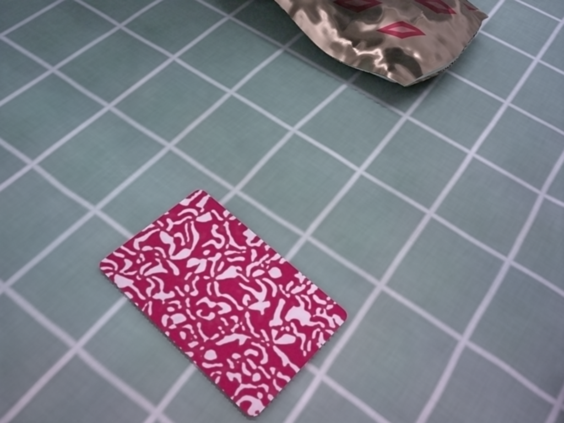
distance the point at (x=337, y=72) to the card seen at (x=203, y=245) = 131 millimeters
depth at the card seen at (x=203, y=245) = 235 millimeters
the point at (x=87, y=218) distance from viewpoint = 238 millimeters
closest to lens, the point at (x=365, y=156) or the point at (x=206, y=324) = the point at (x=206, y=324)
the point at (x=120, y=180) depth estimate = 251 millimeters
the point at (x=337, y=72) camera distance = 308 millimeters
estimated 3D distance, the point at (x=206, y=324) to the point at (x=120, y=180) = 79 millimeters
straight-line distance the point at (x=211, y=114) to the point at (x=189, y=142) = 21 millimeters
